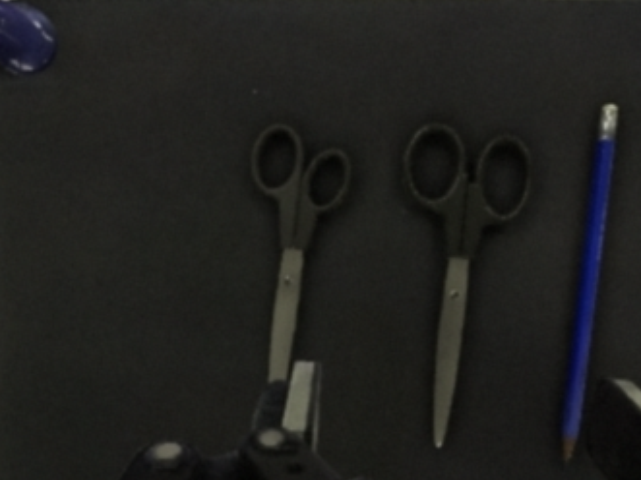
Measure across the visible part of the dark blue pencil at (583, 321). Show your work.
Physical size ≈ 17.4 cm
Edge pixels: (565, 466), (610, 104)
Apparent size = √((610 − 565)² + (466 − 104)²) = 365 px
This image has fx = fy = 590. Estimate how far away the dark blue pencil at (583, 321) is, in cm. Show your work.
Distance from the camera = focal length × physical size / apparent size = 590 × 17.4 / 365 = 28.1 cm
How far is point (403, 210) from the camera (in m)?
0.291
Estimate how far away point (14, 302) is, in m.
0.295
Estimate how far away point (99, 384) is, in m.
0.296
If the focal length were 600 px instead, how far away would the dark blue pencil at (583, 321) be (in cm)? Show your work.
Distance from the camera = focal length × physical size / apparent size = 600 × 17.4 / 365 = 28.6 cm
